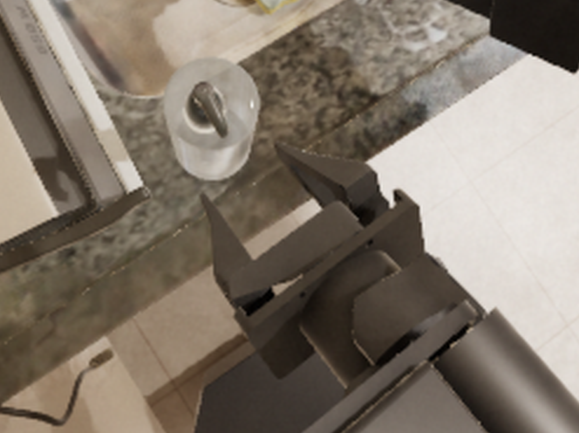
If you measured straight from the clear soap bottle at pixel 209,146 to the black power cord at pixel 57,422 with a ruler, what would you get (mm)? -> Around 307 mm
Can you tell how far pixel 73,239 is from the camera (mm)? -> Around 547 mm
Relative to the camera, is the clear soap bottle at pixel 209,146 nearer than the black power cord at pixel 57,422? -> Yep
How far is pixel 287,150 from me, looking through this camera (mm)? -> Around 372 mm
How much distance separates the camera from pixel 24,78 (mm)? -> Around 568 mm
